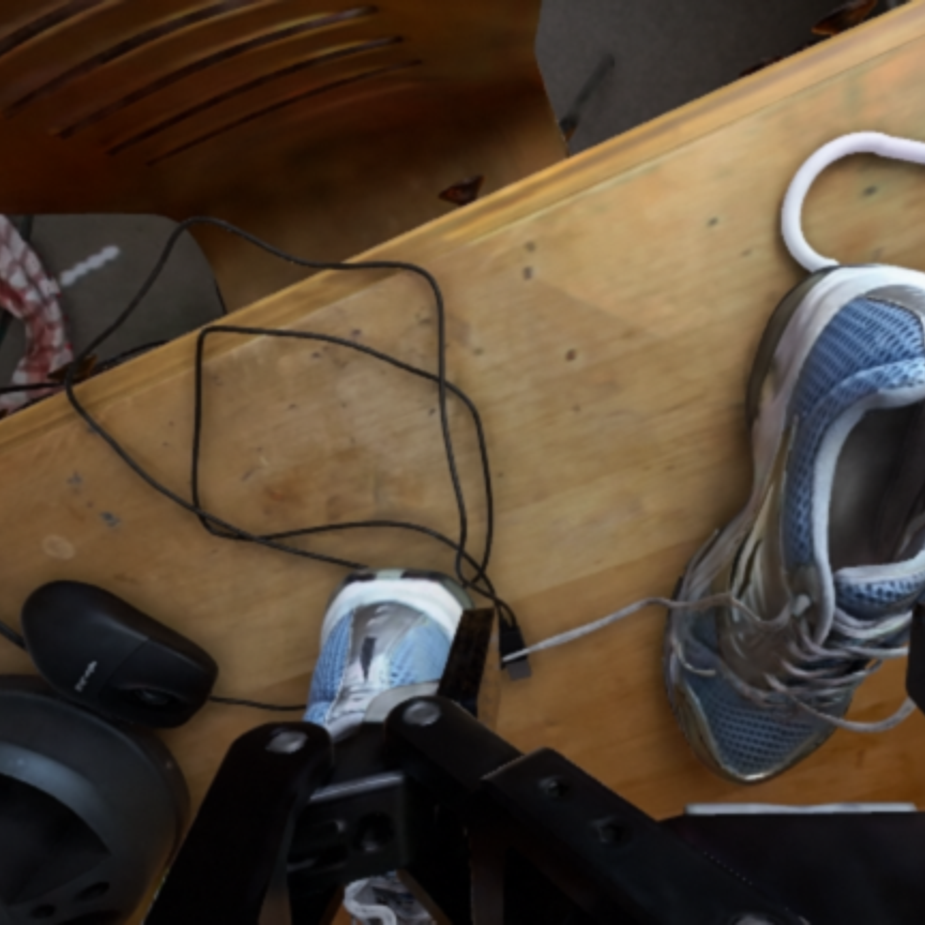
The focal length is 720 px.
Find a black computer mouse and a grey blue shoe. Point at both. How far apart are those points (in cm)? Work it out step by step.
Black computer mouse: pixel (99, 647), depth ~ 37.6 cm
Grey blue shoe: pixel (866, 352), depth ~ 26.2 cm
Difference in the image plane ~ 37.3 cm
Depth difference = 37.6 - 26.2 = 11.4 cm
Distance = sqrt(difference in the image plane**2 + depth difference**2) = sqrt(37.3**2 + 11.4**2) = 39.0 cm
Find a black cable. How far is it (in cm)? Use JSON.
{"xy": [508, 645], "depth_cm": 39.4}
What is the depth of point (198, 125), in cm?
47.5
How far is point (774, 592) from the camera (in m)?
0.29
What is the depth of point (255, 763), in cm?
9.7
